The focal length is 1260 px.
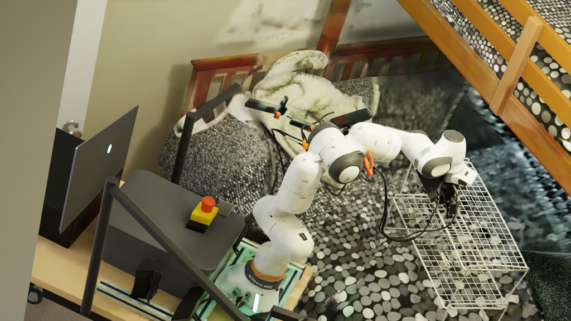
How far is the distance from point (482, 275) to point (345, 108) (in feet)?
2.856

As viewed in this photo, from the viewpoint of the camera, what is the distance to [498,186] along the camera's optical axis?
16.771 ft

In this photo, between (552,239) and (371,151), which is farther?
(552,239)

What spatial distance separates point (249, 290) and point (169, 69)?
4.332ft

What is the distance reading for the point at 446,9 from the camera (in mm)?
4565

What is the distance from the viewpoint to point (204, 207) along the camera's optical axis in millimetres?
4191

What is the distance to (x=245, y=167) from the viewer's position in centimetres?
485.9

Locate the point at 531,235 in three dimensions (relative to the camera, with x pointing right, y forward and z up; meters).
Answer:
(0.960, 4.924, -0.292)

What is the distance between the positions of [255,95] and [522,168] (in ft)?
3.789

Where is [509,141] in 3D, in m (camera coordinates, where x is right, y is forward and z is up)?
(0.952, 5.370, 0.082)

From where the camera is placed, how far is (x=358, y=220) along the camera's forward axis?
4715mm

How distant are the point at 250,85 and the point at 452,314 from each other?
4.927ft

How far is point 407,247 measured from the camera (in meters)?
4.683

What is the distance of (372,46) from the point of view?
5.420m

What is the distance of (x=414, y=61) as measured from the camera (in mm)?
5848

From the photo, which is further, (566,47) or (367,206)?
(367,206)

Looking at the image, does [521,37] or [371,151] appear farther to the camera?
[521,37]
